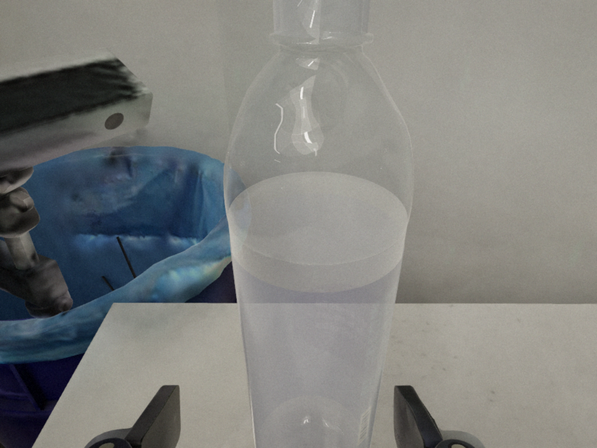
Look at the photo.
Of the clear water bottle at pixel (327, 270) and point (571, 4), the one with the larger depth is point (571, 4).
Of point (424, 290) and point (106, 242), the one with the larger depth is point (106, 242).
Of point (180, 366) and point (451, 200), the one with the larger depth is point (451, 200).
